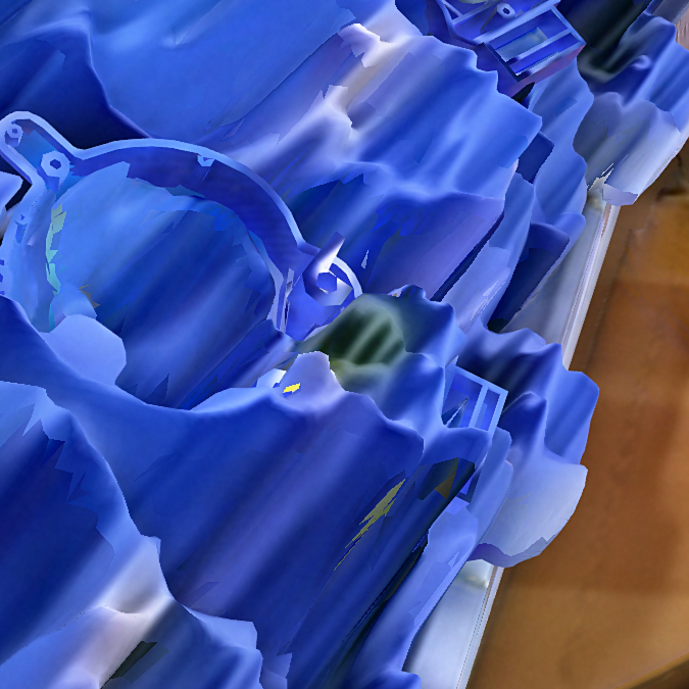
depth from camera for the point at x=445, y=179
Tell me briefly.
Answer:
35.8 cm, roughly.
Tell me whether the point at x=114, y=525 is closer to the camera than the point at x=522, y=473. (Y/N)
Answer:
Y
What's the length of the vector from the point at x=74, y=14 to the point at x=445, y=179? Tell me briefly.
Answer:
About 8.2 cm.
Give me the depth of the point at x=198, y=43. Tell me briefly.
Answer:
Roughly 37.0 cm.
